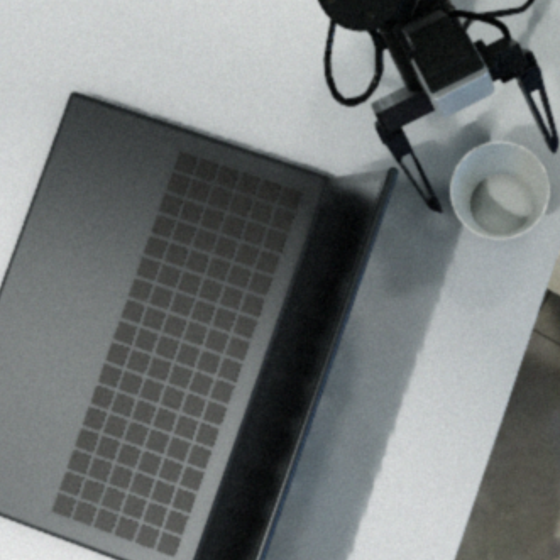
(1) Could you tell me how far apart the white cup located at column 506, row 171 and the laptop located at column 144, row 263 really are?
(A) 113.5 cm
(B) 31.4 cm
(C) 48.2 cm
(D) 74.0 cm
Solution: (B) 31.4 cm
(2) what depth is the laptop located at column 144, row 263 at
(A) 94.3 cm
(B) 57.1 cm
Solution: (A) 94.3 cm
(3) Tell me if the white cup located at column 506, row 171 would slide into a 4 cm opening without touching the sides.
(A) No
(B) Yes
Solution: (A) No
